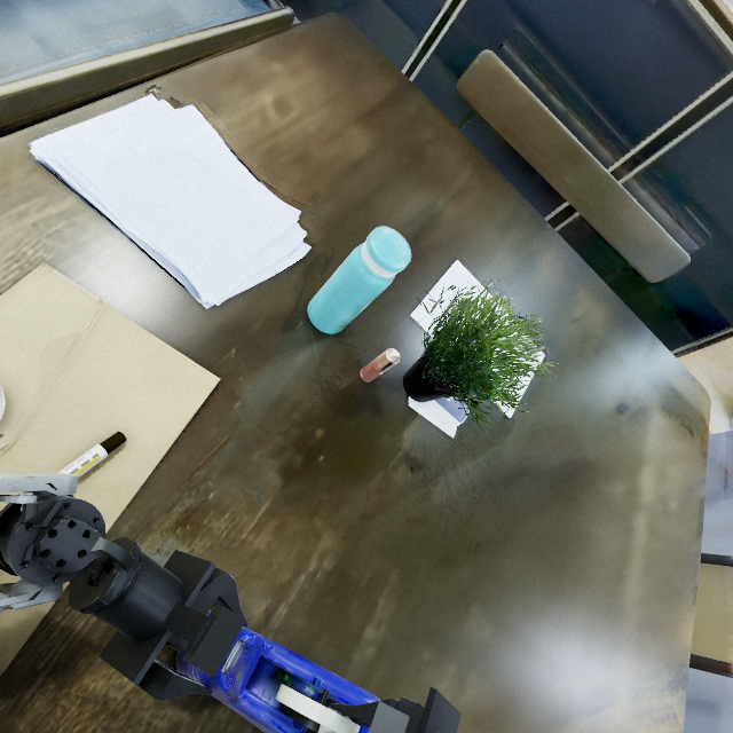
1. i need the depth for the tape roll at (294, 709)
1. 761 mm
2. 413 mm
2.
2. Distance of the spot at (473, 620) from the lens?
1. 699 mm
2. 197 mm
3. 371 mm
1.
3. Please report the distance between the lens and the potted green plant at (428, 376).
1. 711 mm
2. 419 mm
1.
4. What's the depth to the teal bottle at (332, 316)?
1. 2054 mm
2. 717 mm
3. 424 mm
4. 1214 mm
2.
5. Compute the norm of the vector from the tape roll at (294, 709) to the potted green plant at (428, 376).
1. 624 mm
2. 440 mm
2.
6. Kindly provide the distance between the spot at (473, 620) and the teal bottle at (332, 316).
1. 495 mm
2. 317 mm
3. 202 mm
1.
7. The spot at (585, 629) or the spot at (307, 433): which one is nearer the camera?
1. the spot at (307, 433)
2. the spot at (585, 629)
1.
